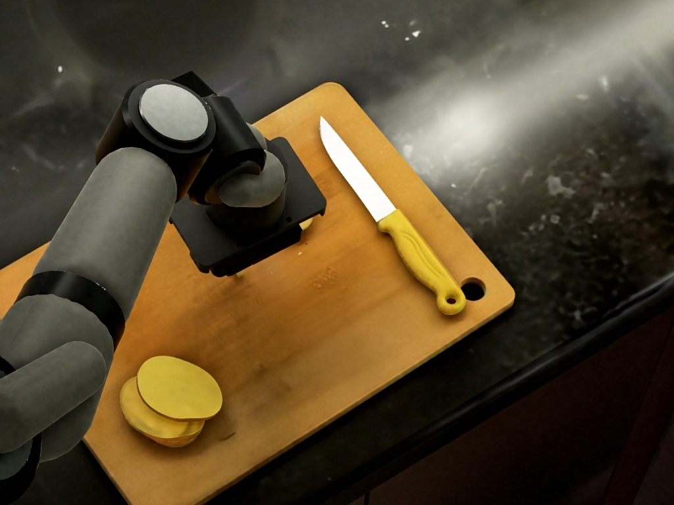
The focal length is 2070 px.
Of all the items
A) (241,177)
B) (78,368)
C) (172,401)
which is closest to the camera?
(78,368)

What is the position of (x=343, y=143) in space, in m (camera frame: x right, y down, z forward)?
(0.005, -0.085, 1.600)

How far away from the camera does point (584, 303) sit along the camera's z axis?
1559 millimetres

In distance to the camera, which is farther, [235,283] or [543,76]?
[543,76]

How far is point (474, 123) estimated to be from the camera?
163.2cm

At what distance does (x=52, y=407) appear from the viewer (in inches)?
42.51

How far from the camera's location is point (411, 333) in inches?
60.23

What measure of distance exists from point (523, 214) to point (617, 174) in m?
0.08

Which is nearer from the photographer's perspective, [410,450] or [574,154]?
[410,450]

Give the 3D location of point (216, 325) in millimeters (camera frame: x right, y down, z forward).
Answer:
(-89, 54, 1527)

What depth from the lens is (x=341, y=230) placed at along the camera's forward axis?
1.57 meters

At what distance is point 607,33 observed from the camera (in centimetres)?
167.9

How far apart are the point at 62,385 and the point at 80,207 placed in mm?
163

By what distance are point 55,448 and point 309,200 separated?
0.38 m

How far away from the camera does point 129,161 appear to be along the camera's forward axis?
1.25 meters

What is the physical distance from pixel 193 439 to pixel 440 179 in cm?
29.4

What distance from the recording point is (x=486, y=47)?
1.67m

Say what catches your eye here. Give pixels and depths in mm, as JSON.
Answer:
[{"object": "potato slice", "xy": [128, 404], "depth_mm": 1473}, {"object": "knife", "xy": [411, 242], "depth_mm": 1553}]
